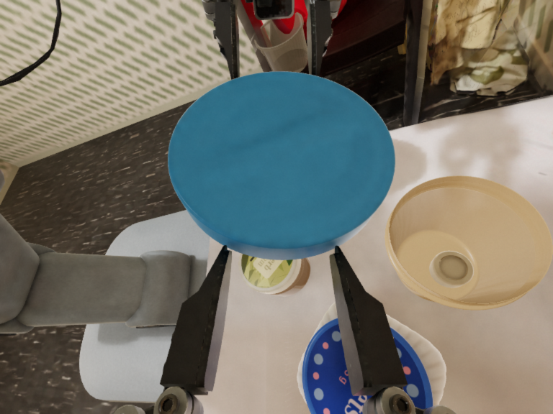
What distance along the pointing axis separates the jaws from the large beige container near (470, 212)?
a. 2 inches
b. 1 inch
c. 5 inches
c
Estimate the left/right move needed to align the gripper with the large beige container near (470, 212).
a. left: 9 inches
b. right: 9 inches
b
